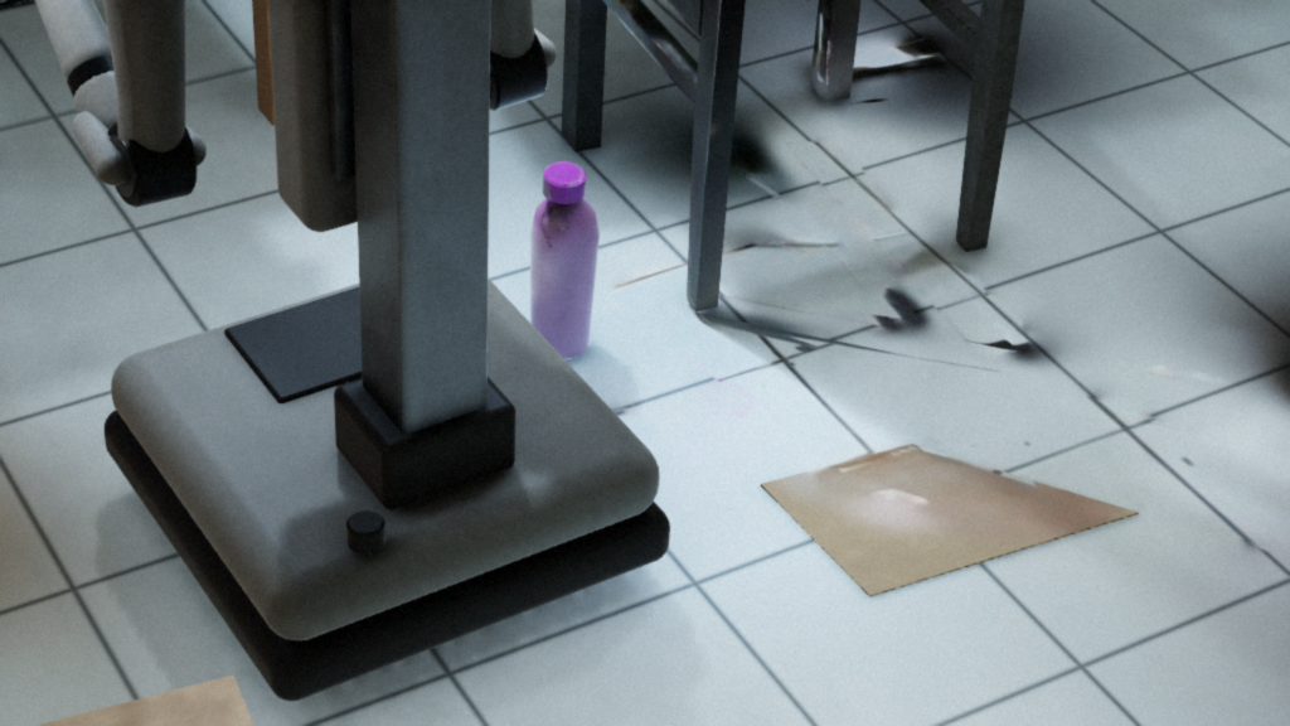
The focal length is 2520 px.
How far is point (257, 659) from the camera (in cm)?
264.8
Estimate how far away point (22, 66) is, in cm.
370.6
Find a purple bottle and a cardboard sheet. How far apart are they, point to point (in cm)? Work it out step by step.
Purple bottle: pixel (552, 295), depth: about 314.2 cm
Cardboard sheet: pixel (946, 507), depth: about 301.6 cm
Difference across the image: about 54.1 cm
Depth difference = 314.2 - 301.6 = 12.6 cm
Distance = sqrt(difference across the image^2 + depth difference^2) = sqrt(54.1^2 + 12.6^2) = 55.5 cm
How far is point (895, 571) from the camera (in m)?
2.922
